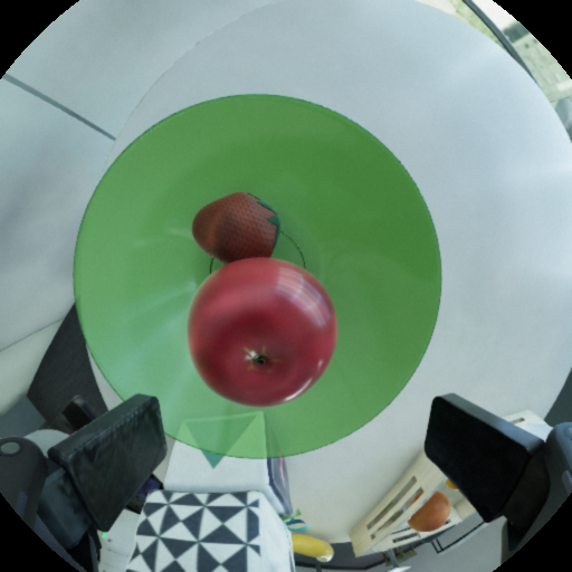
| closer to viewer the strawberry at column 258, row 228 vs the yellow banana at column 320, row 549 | the strawberry |
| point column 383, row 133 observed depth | 15.2 centimetres |
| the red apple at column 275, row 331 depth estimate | 8.8 centimetres |
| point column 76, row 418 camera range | 24.9 centimetres |
